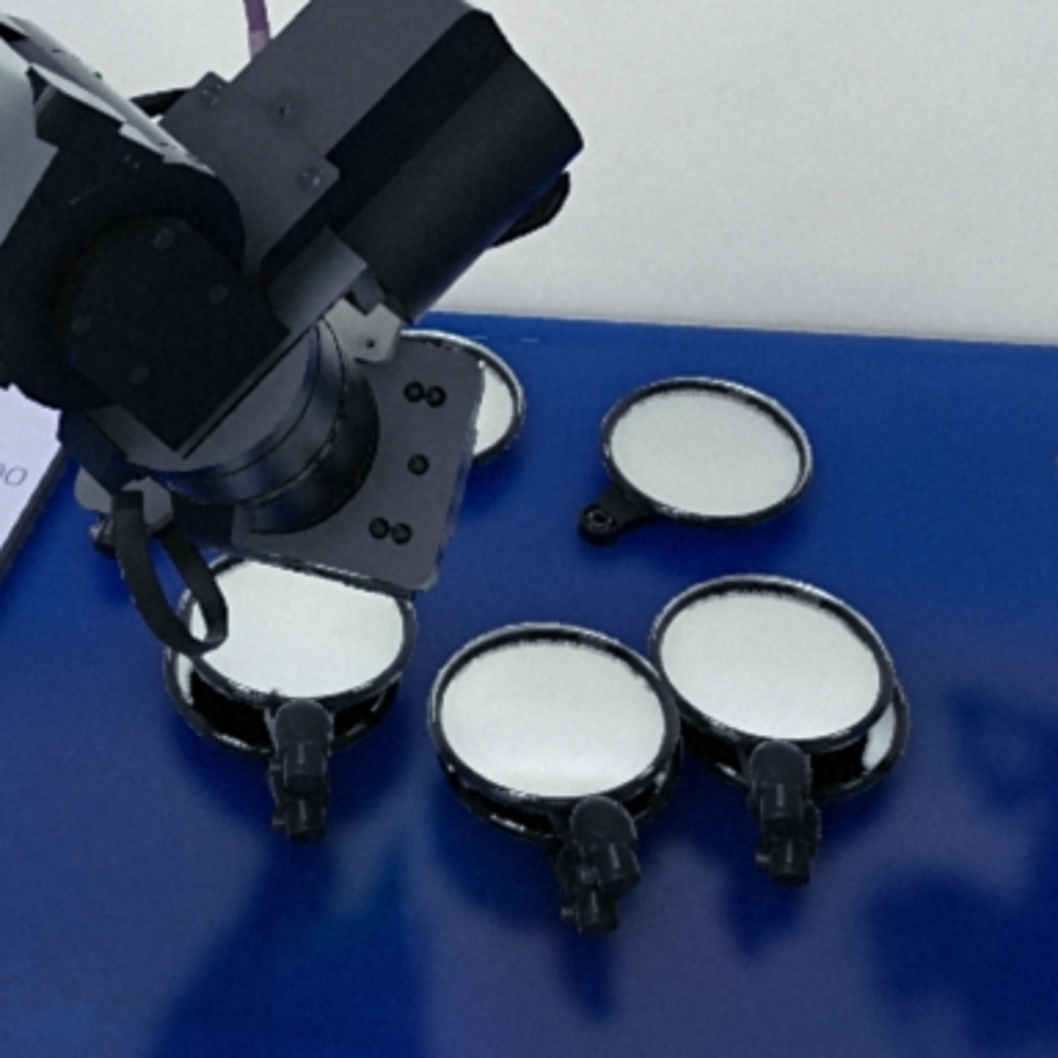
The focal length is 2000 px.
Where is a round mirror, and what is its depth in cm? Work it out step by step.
Pixel: (681, 433)
Edge pixels: (606, 466), (806, 441)
Span in pixels = √((806 - 606)² + (466 - 441)²) = 202 px
Real span ≈ 8.0 cm
Depth = focal length · real span / span in pixels = 2000 · 8.0 / 202 = 79.2 cm
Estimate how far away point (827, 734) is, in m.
0.636
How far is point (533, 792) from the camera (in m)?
0.619
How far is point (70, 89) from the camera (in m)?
0.359
